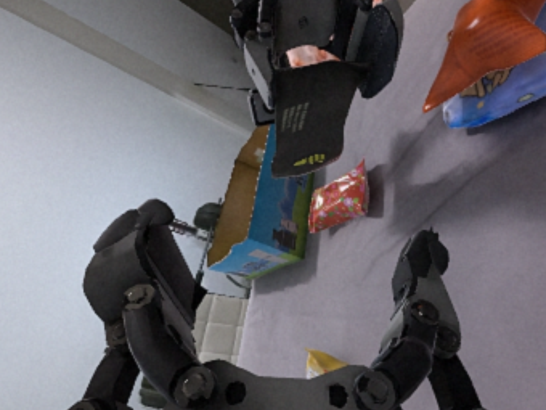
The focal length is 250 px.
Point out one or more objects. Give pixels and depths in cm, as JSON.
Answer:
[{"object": "black wipes pack", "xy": [302, 97], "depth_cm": 21.4}, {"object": "orange snack bag", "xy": [506, 44], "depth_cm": 16.9}, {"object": "red floral wipes pack", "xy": [336, 206], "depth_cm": 34.1}]

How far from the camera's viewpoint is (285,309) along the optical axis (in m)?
0.424

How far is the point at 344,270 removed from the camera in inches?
12.35

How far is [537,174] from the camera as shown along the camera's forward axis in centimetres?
16.8

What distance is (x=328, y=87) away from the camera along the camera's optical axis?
21.3cm

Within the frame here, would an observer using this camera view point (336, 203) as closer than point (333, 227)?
Yes

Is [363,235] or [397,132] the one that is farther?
[397,132]

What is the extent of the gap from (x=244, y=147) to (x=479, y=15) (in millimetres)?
583

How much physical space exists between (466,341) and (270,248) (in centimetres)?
29.5

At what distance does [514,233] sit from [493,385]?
0.106m

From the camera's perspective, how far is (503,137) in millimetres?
203

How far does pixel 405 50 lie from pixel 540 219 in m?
0.333

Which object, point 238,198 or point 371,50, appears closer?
point 371,50

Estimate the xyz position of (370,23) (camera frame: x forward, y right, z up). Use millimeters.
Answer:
(201, 74, 127)

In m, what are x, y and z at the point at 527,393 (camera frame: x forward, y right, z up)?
(0.116, 0.154, -0.113)

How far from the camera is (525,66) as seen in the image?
0.185m

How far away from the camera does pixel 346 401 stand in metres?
0.053

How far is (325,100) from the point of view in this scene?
221mm
